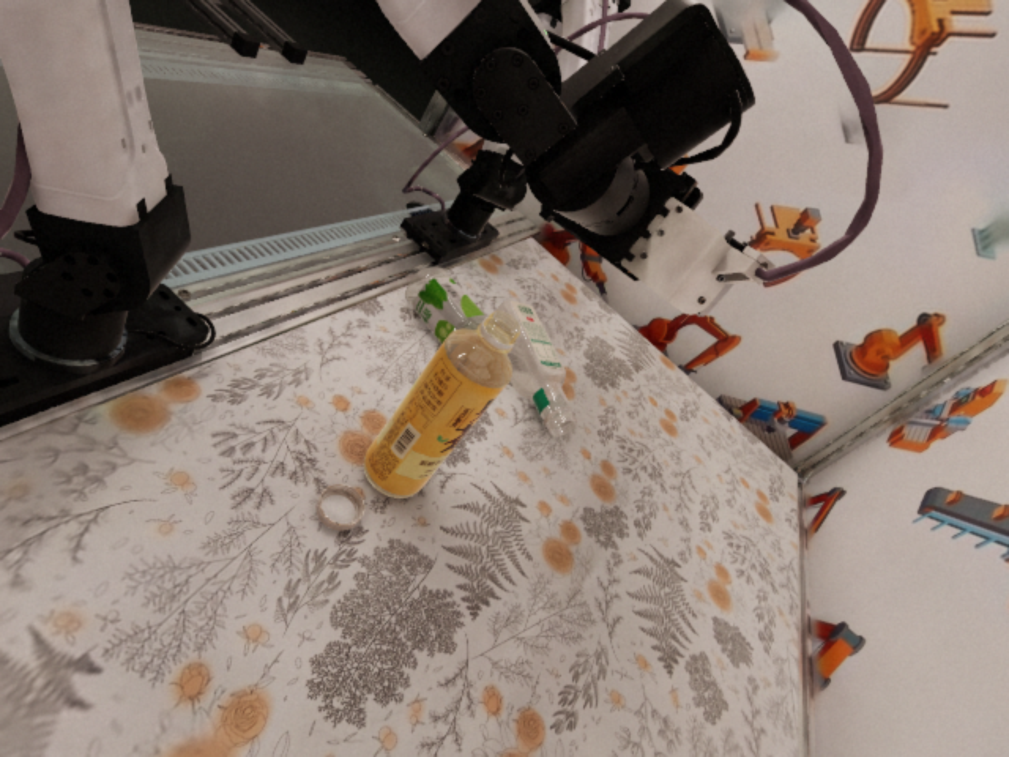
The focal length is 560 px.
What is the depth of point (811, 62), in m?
0.921
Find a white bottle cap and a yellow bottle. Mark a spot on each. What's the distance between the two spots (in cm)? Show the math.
White bottle cap: at (335, 507), depth ≈ 49.2 cm
Yellow bottle: at (426, 426), depth ≈ 46.9 cm
Difference in the image plane ≈ 11.0 cm
Depth difference = 49.2 - 46.9 = 2.3 cm
Straight-line distance = sqrt(difference in the image plane^2 + depth difference^2) = sqrt(11.0^2 + 2.3^2) = 11.2 cm
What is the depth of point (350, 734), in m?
0.384
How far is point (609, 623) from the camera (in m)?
0.577
